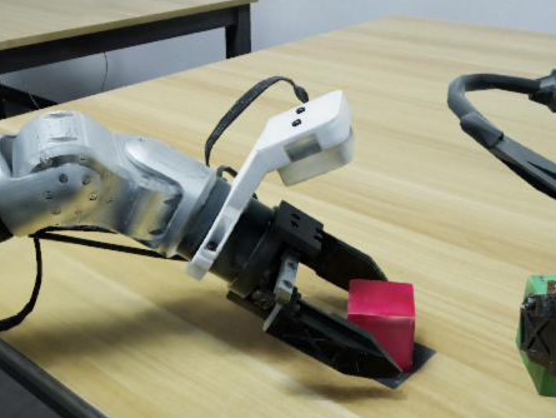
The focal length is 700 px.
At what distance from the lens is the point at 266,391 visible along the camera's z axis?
0.406 meters

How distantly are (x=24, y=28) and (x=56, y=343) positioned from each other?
1114 millimetres

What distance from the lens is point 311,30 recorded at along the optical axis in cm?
218.7

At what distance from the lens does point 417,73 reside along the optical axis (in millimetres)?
1063

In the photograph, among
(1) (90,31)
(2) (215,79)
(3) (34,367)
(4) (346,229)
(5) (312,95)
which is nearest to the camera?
(3) (34,367)

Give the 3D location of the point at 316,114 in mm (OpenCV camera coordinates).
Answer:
(21, -51, 374)

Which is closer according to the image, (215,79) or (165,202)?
(165,202)

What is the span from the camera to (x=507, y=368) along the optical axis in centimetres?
42.8

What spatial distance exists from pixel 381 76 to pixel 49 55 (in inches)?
27.76

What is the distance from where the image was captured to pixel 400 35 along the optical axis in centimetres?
131.3

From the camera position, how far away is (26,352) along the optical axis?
1.432 ft

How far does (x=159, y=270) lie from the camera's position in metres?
0.529

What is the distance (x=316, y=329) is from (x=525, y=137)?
0.523 meters

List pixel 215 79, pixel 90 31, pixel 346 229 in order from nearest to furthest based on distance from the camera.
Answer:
pixel 346 229, pixel 215 79, pixel 90 31

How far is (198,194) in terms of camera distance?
1.296 ft

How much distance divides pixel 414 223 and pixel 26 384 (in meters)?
0.339

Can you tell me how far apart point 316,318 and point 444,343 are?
11.3 centimetres

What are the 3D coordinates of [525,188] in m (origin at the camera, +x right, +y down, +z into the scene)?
(0.235, -0.020, 0.673)

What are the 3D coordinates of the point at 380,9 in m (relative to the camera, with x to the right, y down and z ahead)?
(0.293, -0.571, 2.005)

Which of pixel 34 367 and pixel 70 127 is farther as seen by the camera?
pixel 34 367

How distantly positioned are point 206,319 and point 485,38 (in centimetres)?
100.1

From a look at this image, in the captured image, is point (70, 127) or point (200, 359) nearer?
point (70, 127)

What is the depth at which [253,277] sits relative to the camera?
0.401m
